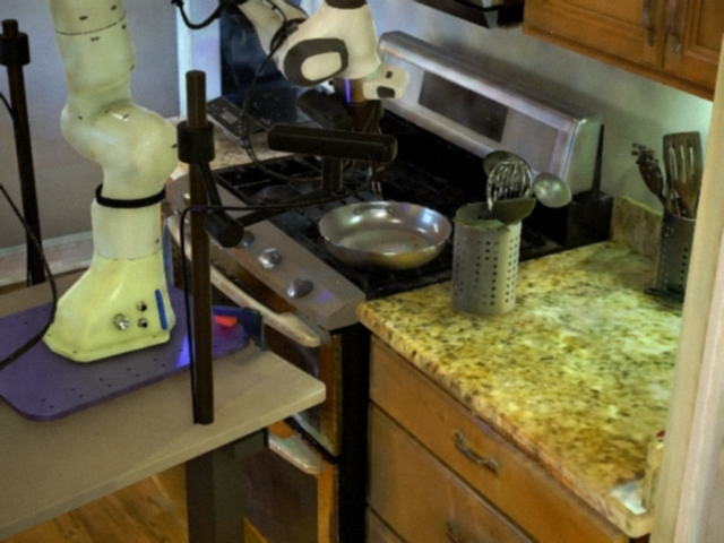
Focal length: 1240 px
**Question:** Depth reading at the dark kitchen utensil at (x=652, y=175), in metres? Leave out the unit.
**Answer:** 2.34

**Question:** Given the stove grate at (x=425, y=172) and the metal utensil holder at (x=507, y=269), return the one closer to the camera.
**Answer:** metal utensil holder

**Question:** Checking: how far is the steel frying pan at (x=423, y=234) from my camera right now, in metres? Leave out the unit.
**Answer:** 2.56

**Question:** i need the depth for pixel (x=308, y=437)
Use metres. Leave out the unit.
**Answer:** 2.55

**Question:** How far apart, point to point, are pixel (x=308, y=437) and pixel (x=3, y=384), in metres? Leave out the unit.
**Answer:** 0.78

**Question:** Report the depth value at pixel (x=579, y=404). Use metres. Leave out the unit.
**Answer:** 2.03

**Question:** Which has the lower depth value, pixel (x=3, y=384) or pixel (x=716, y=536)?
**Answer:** pixel (x=716, y=536)

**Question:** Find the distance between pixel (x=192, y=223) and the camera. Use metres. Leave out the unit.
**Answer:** 1.73

